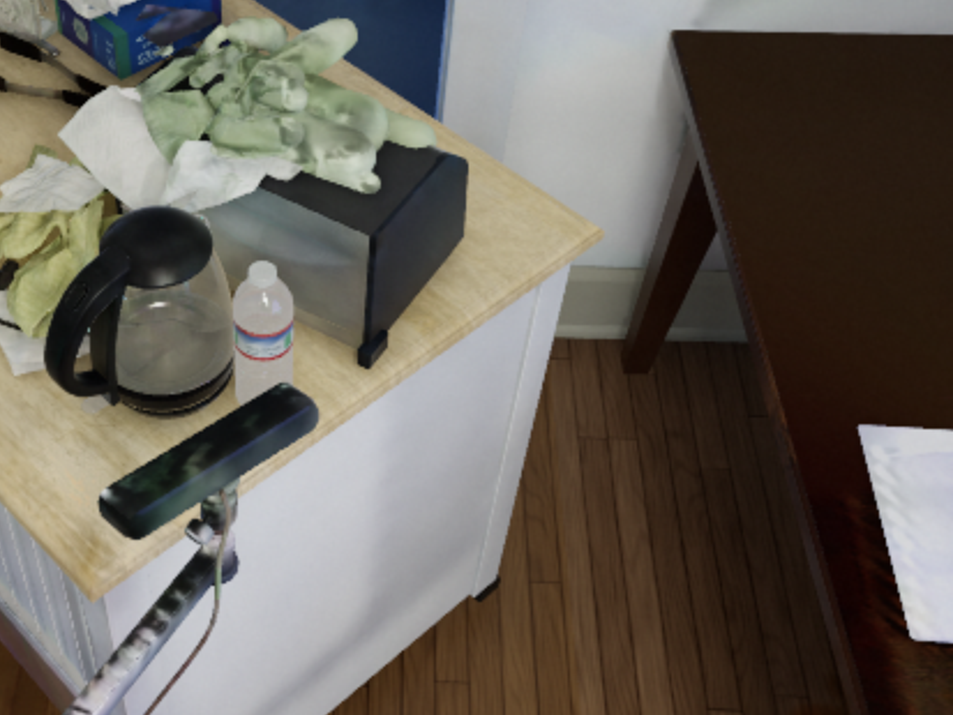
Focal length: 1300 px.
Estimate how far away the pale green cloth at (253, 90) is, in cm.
149.0
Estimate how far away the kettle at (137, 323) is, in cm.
141.9
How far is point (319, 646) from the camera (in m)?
1.902
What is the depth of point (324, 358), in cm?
149.7
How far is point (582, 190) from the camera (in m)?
2.461
